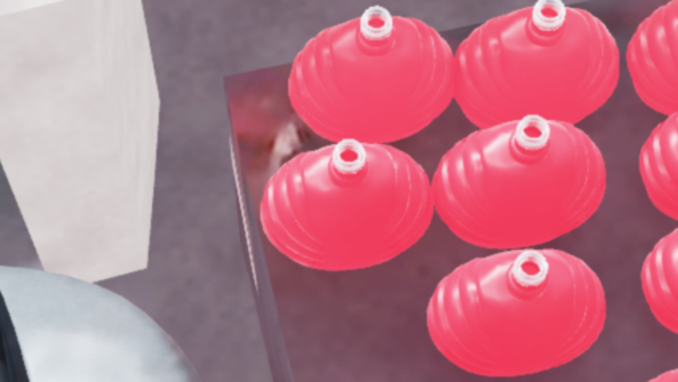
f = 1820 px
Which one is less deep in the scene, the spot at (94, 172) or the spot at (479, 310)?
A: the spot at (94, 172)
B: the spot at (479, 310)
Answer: B
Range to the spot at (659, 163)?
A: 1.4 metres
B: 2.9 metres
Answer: A
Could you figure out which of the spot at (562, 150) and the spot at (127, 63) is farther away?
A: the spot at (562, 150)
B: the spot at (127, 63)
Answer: B
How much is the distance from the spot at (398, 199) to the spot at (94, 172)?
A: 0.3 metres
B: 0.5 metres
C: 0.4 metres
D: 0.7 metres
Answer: C
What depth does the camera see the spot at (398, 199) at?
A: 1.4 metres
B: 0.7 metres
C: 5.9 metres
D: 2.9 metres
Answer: A
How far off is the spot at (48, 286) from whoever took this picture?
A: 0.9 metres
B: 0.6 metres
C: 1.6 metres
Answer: C
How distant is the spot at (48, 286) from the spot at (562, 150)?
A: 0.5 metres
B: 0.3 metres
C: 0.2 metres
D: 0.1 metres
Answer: A
